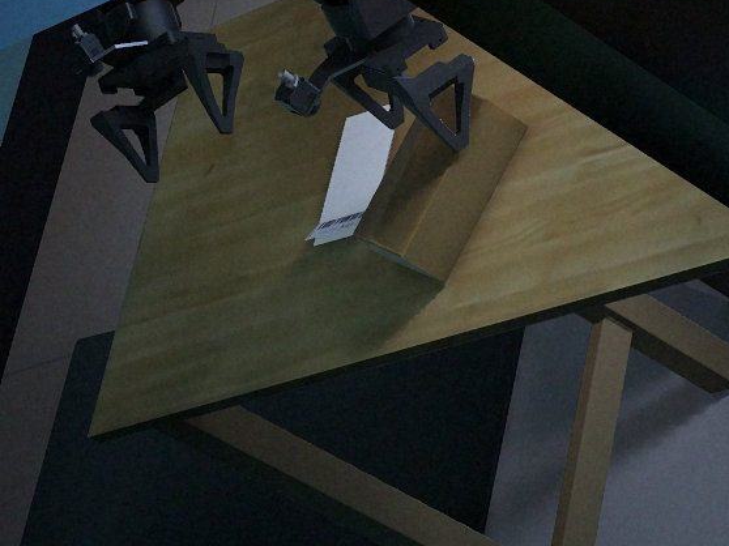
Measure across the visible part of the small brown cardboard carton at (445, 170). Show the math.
Actual size ≈ 15.3 cm
Opposite edges: (397, 262), (484, 99)
Size in pixels = √((484 - 397)² + (262 - 99)²) = 185 px
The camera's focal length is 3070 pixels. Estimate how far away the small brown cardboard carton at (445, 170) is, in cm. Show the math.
Depth = focal length · actual size / size in pixels = 3070 · 15.3 / 185 = 253.9 cm
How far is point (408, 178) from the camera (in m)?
2.539
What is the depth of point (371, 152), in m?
2.711
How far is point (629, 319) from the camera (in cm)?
328.7
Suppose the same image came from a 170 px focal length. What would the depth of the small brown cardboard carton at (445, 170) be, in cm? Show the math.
Depth = focal length · actual size / size in pixels = 170 · 15.3 / 185 = 14.1 cm
